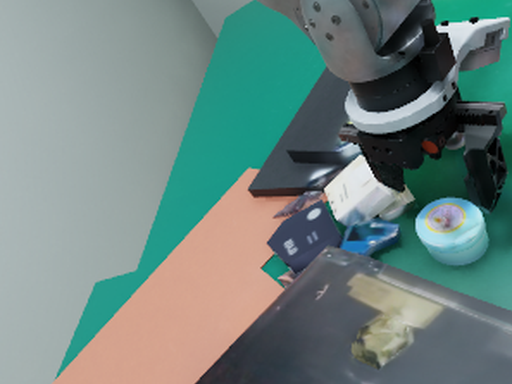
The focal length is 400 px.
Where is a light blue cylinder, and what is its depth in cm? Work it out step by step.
Location: (462, 233)
Edge pixels: (451, 198), (451, 265)
Size in the image = 265 − 198 = 67 px
True size ≈ 5.8 cm
Depth = focal length × true size / size in the image = 400 × 5.8 / 67 = 34.6 cm
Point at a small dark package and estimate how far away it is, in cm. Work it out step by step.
Location: (293, 245)
Edge pixels: (277, 255), (334, 219)
Size in the image = √((334 − 277)² + (255 − 219)²) = 67 px
True size ≈ 7.3 cm
Depth = focal length × true size / size in the image = 400 × 7.3 / 67 = 43.6 cm
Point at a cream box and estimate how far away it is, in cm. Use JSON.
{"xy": [350, 204], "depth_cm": 40.9}
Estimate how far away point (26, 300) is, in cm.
128.4
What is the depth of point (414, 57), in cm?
21.6
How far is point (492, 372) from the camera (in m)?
0.250
